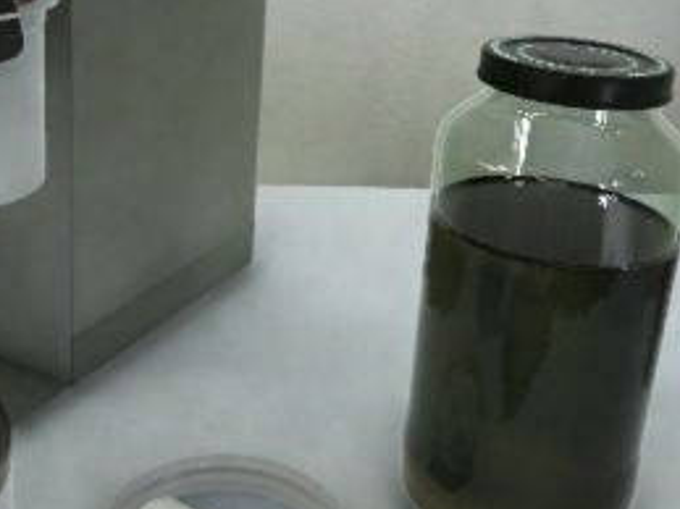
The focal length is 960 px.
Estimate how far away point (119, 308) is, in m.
0.448
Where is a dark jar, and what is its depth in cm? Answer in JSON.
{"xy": [523, 381], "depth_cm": 32.2}
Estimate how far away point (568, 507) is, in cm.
33.6
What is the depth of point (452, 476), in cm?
34.5
